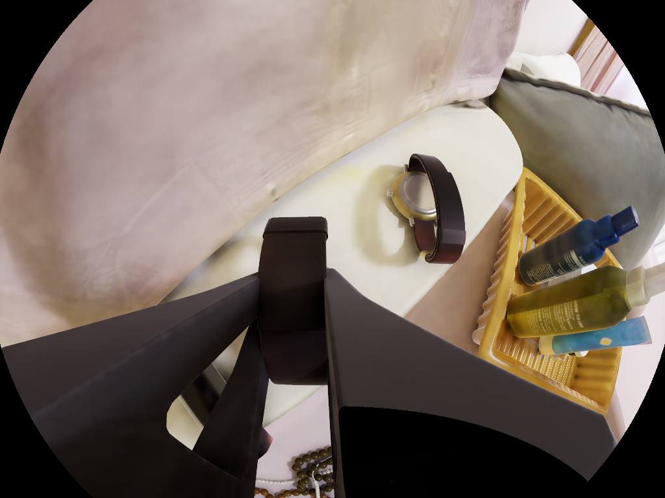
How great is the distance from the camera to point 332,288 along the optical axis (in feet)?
0.159

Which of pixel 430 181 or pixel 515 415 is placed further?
pixel 430 181

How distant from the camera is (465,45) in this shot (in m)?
0.098

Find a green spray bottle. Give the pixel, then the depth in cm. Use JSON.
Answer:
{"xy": [560, 301], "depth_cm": 12.6}

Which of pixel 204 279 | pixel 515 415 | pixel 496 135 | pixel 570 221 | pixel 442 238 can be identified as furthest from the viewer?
pixel 570 221

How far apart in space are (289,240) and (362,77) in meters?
0.079

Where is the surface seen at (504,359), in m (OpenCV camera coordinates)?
(0.124, 0.080, 0.127)

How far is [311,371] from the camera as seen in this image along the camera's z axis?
6.1cm

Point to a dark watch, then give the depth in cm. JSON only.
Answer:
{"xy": [301, 253], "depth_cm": 6.2}

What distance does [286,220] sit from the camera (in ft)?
0.232

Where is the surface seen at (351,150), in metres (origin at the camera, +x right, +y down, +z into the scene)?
(0.011, -0.056, 0.127)

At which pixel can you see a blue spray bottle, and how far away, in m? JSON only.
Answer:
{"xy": [557, 257], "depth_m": 0.154}

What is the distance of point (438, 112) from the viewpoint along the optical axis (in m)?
0.158

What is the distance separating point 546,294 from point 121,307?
0.291 metres

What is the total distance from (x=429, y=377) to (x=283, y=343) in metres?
0.048

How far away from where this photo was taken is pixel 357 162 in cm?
13.6

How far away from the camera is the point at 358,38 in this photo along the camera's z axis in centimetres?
6.4

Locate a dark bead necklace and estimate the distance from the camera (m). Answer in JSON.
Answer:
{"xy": [308, 473], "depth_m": 0.140}

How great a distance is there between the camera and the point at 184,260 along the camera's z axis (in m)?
0.094

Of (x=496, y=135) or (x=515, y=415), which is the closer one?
(x=515, y=415)

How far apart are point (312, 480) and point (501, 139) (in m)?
0.343
